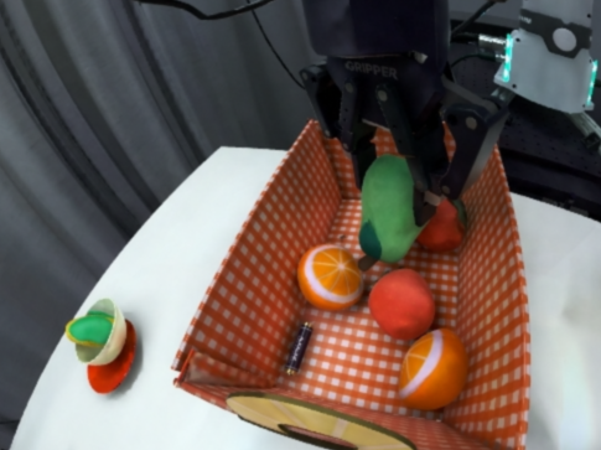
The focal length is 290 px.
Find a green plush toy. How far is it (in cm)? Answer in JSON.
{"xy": [382, 243], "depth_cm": 20.2}
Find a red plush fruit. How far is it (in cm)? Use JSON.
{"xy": [390, 296], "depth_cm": 19.1}
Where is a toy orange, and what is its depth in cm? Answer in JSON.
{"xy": [440, 376], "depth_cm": 14.7}
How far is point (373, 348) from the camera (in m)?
0.215
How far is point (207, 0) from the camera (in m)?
0.721
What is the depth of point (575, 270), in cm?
21.7
